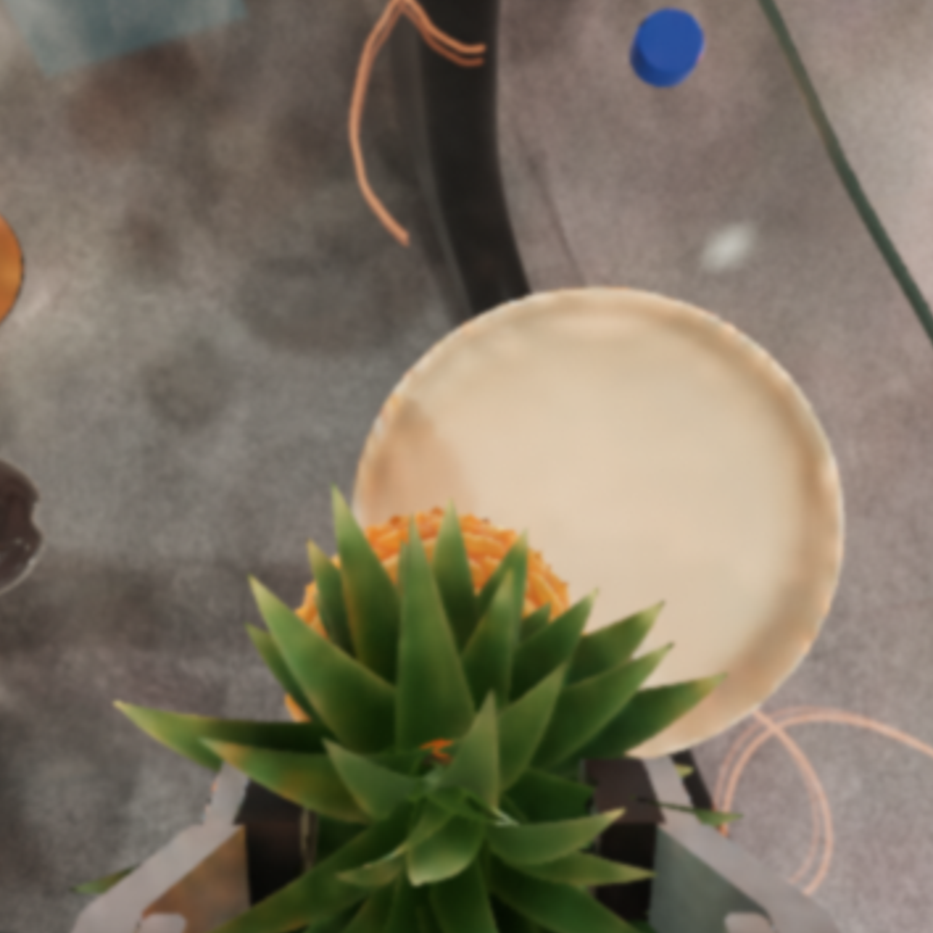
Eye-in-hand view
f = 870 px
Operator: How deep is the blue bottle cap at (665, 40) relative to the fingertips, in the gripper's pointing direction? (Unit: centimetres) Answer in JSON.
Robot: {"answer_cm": 27.6}
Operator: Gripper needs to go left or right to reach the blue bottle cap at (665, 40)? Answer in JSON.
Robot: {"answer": "right"}
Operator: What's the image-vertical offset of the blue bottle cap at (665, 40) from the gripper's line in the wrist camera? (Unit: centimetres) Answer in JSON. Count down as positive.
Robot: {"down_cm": -15.2}
